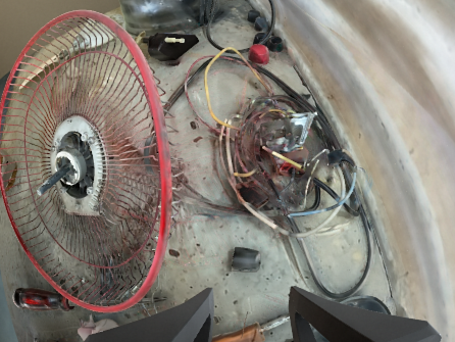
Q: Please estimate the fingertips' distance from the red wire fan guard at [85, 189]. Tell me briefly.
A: 0.203 metres, roughly.
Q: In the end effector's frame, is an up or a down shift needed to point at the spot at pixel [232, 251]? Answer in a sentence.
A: Move the gripper down.
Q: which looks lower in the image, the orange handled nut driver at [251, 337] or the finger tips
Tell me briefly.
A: In the image, the orange handled nut driver at [251, 337] appears lower than the finger tips.
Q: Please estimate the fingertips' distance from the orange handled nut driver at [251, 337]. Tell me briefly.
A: 0.116 metres, roughly.
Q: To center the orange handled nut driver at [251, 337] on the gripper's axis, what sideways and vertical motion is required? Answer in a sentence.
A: It's 0.005 metres right and 0.096 metres down.
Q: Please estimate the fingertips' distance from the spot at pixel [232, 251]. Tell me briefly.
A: 0.116 metres, roughly.
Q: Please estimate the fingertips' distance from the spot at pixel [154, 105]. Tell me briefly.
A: 0.113 metres, roughly.
